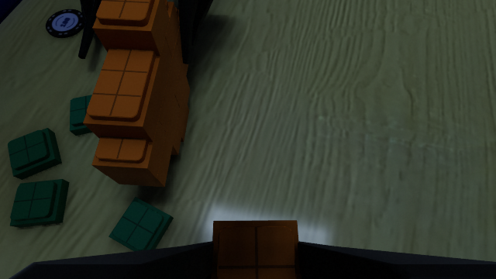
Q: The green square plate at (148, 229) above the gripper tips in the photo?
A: Yes.
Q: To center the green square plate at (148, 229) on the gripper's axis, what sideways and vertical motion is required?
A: You'd move 7.2 centimeters left and 2.0 centimeters down.
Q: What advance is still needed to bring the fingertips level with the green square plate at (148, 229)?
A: About 8.0 centimeters, forward only.
